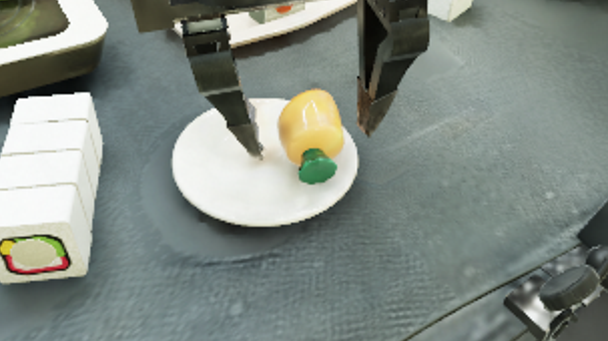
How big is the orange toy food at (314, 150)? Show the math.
Actual size ≈ 4.8 cm
Edge pixels: (301, 94), (322, 182)
Size in pixels = √((322 - 301)² + (182 - 94)²) = 90 px
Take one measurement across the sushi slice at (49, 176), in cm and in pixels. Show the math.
Actual size ≈ 4.4 cm
Edge pixels: (1, 158), (92, 193)
Size in pixels = √((92 - 1)² + (193 - 158)²) = 97 px
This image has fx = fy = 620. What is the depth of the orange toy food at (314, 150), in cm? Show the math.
Depth = focal length · actual size / size in pixels = 620 · 4.8 / 90 = 33.1 cm
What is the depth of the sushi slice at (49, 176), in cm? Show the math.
Depth = focal length · actual size / size in pixels = 620 · 4.4 / 97 = 28.1 cm
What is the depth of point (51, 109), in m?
0.317
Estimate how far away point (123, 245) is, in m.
0.300
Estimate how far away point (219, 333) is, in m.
0.267
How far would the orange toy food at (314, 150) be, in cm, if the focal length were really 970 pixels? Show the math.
Depth = focal length · actual size / size in pixels = 970 · 4.8 / 90 = 51.7 cm
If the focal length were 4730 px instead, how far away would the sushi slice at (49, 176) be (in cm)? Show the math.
Depth = focal length · actual size / size in pixels = 4730 · 4.4 / 97 = 214.6 cm
